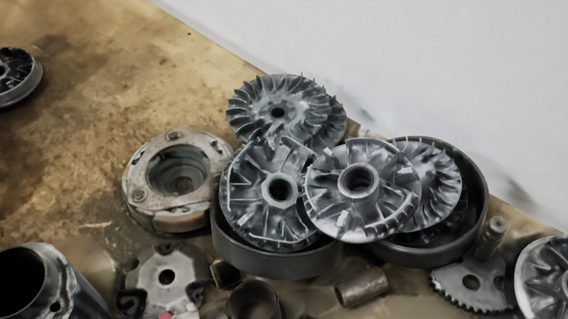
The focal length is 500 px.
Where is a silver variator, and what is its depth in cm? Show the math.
Position in the image: (239, 189)
Endpoints: (268, 137), (271, 251)
Apparent size = √((271 - 268)² + (251 - 137)²) = 114 px
Physical size ≈ 11.0 cm
Depth = focal length · physical size / apparent size = 500 · 11.0 / 114 = 48.2 cm
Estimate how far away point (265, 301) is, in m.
0.466
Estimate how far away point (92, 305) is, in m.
0.430
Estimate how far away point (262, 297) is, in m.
0.461
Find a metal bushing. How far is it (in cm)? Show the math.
Position in the image: (355, 284)
Endpoints: (336, 297), (386, 276)
Apparent size = √((386 - 336)² + (297 - 276)²) = 54 px
Physical size ≈ 4.9 cm
Depth = focal length · physical size / apparent size = 500 · 4.9 / 54 = 45.4 cm
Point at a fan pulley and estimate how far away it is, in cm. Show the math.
Position in the image: (303, 117)
Endpoints: (228, 106), (331, 109)
Apparent size = √((331 - 228)² + (109 - 106)²) = 103 px
Physical size ≈ 12.1 cm
Depth = focal length · physical size / apparent size = 500 · 12.1 / 103 = 58.7 cm
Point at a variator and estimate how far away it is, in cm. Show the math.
Position in the image: (393, 204)
Endpoints: (306, 213), (414, 168)
Apparent size = √((414 - 306)² + (213 - 168)²) = 117 px
Physical size ≈ 10.4 cm
Depth = focal length · physical size / apparent size = 500 · 10.4 / 117 = 44.4 cm
